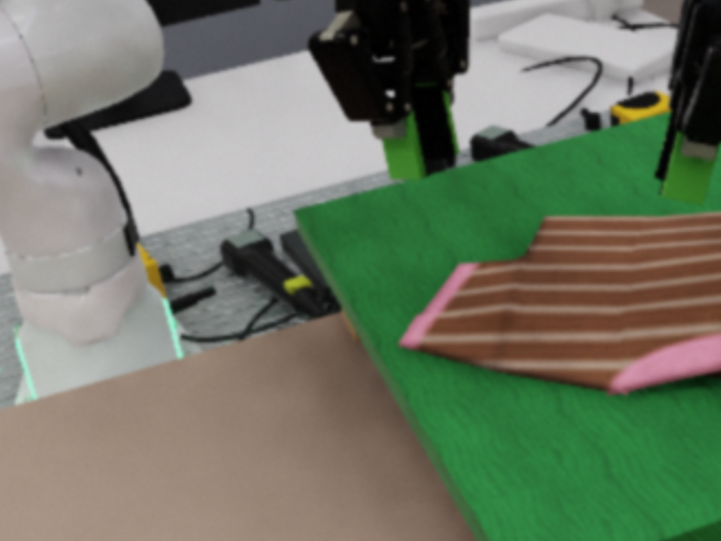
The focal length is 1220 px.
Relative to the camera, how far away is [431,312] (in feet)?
2.650

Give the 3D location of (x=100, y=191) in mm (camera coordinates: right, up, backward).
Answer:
(-230, 70, -1093)

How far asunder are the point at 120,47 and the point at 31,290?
23.4cm

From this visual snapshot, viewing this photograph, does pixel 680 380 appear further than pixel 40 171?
No

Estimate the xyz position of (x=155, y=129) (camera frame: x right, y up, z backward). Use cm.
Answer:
(-32.0, 22.1, -192.8)

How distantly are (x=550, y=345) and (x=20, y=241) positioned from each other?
1.761 feet

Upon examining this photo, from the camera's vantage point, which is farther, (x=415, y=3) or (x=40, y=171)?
(x=40, y=171)

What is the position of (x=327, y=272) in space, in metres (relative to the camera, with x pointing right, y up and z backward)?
(-0.024, -0.002, -0.904)

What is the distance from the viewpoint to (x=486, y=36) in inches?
80.70

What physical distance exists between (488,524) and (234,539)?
23.4 centimetres

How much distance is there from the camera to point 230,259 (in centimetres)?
137.5

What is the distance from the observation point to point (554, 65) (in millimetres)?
1912

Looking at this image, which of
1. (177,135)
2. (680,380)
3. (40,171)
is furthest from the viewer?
(177,135)

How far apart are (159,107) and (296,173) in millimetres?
388

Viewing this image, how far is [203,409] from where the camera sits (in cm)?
94.2

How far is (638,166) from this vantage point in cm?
96.4

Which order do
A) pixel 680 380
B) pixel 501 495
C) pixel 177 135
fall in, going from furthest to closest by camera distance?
pixel 177 135 > pixel 680 380 > pixel 501 495

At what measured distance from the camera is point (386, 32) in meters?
0.691

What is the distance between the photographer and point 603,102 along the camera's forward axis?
175.0 centimetres

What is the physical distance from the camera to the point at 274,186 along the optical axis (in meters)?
1.667

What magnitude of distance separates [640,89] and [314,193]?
0.542 meters

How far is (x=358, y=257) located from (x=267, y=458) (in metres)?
0.159
